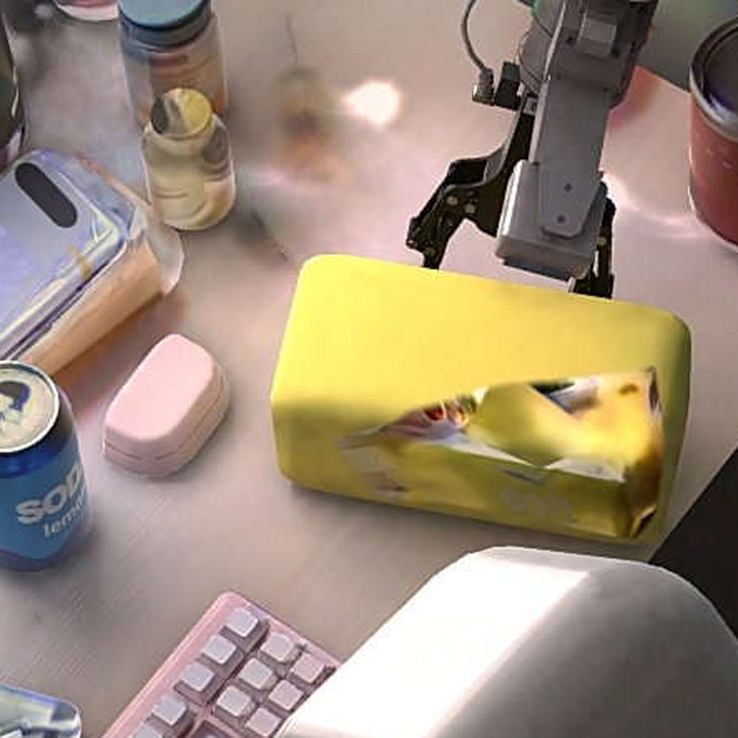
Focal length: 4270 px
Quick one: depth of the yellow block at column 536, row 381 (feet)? 7
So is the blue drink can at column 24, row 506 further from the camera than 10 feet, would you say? No
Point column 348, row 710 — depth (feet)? 5
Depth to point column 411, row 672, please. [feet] 5
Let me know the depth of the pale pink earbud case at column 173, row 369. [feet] 8
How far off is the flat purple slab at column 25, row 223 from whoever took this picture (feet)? 8
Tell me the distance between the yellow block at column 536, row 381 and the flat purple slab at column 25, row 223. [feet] 1
